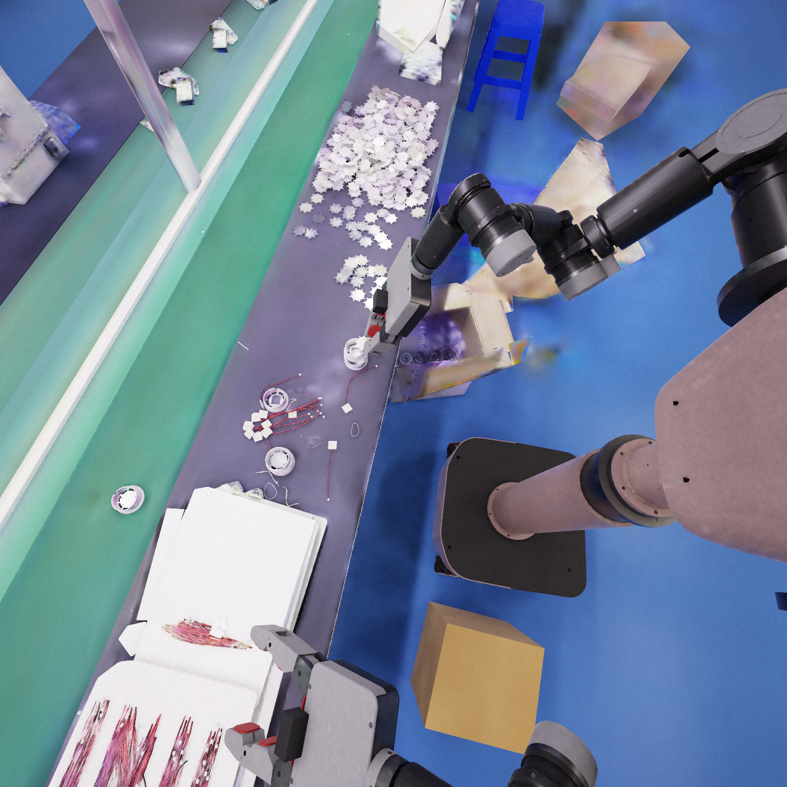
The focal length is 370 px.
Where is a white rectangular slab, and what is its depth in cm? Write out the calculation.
Position in the image: (209, 552)
Endpoints: (164, 573), (286, 614)
Span in pixels = √((286 − 164)² + (614 − 573)²) = 129 px
Actual span ≈ 24.2 cm
Depth = focal length × actual span ÷ span in pixels = 370 × 24.2 ÷ 129 = 69.4 cm
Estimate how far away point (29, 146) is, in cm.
104.9
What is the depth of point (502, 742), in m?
1.012
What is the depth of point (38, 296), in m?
0.965
